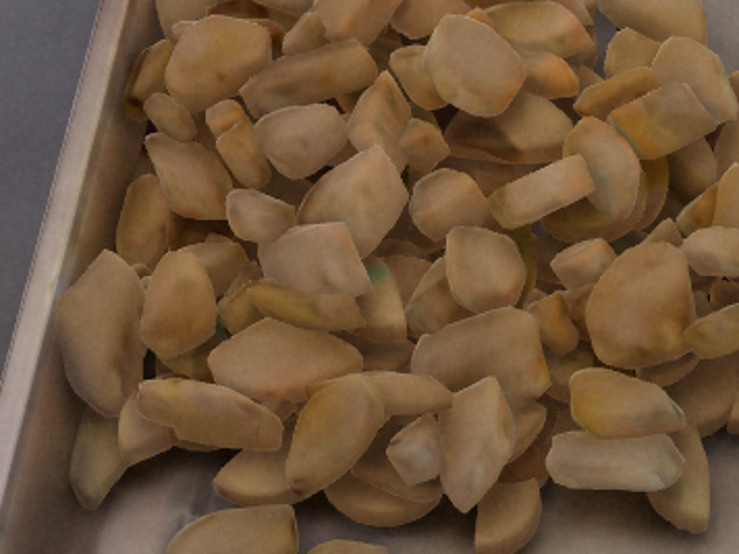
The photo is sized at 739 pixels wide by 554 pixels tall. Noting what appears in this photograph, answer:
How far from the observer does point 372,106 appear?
847mm

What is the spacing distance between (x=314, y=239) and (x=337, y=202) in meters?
0.016

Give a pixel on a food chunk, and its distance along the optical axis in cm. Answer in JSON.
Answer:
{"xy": [108, 318], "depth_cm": 82.4}

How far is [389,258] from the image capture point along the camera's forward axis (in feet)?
2.784

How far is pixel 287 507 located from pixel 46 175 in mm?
158

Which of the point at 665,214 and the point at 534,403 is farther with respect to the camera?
the point at 665,214

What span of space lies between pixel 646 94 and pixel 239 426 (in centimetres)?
16.8

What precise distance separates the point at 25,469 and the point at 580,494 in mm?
169

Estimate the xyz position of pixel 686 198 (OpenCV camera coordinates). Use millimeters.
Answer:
(101, -25, 871)

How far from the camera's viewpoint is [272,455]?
82.3cm

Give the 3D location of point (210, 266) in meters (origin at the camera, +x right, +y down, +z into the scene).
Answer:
(-0.048, -0.003, 0.832)

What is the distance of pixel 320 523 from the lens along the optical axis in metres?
0.825

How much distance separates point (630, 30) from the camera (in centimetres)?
91.9

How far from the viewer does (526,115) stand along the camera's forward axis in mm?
866

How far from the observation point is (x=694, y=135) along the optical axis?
86.3cm

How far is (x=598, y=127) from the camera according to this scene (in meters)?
0.848

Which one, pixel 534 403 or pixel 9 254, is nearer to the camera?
pixel 534 403
